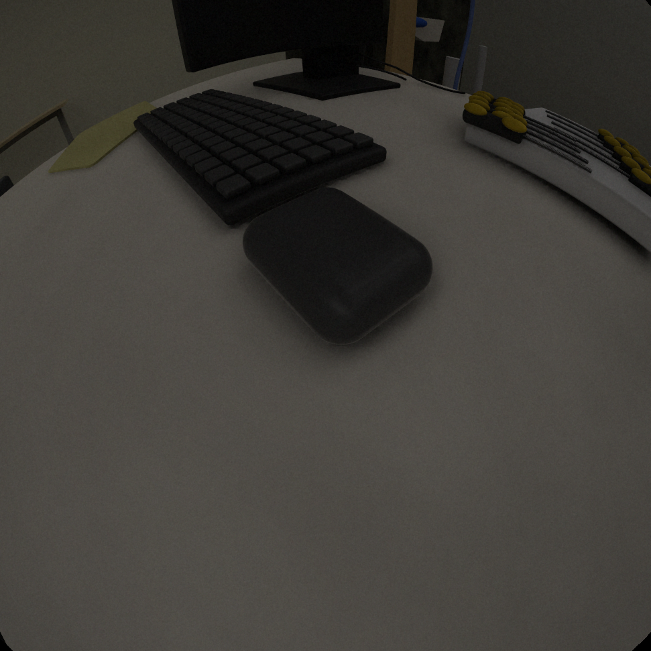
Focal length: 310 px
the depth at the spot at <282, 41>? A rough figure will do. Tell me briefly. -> Roughly 26 centimeters from the viewpoint.
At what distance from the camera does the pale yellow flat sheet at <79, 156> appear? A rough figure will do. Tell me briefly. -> 28 centimeters or so.
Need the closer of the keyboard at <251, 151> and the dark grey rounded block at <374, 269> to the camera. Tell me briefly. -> The dark grey rounded block, it seems.
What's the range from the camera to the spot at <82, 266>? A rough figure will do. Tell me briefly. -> That's 15 centimeters.
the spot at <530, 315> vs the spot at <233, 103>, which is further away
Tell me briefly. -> The spot at <233, 103>, it's more distant.
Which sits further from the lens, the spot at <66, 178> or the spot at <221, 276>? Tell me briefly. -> The spot at <66, 178> is further away.
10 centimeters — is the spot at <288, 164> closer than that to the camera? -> No.
